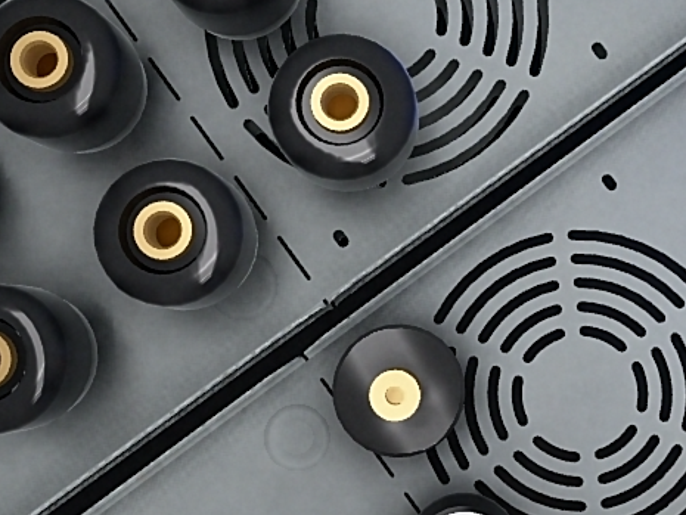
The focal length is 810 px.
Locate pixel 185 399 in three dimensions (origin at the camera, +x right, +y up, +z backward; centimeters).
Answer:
(-3.8, -3.5, -20.0)

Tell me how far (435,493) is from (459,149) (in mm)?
88

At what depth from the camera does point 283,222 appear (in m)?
0.202

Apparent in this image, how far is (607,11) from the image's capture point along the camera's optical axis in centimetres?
19.7

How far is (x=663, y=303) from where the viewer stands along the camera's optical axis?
0.659ft

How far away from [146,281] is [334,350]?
0.058 meters

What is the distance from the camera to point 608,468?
0.652ft

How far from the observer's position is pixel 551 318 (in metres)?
0.204

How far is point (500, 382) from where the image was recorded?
204mm

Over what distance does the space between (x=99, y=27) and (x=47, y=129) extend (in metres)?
0.024

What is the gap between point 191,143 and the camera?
0.677 feet

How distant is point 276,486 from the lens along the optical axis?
20.9 cm

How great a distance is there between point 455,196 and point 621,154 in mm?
48

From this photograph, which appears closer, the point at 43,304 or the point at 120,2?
the point at 43,304

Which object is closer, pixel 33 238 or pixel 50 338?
pixel 50 338

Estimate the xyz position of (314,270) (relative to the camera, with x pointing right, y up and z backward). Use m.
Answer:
(-0.006, -0.004, -0.199)

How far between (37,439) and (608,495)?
0.143 m

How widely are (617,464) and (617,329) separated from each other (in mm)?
35

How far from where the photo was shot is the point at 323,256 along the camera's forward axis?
0.655 feet

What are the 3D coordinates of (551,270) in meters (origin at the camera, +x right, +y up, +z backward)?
(0.055, -0.004, -0.205)
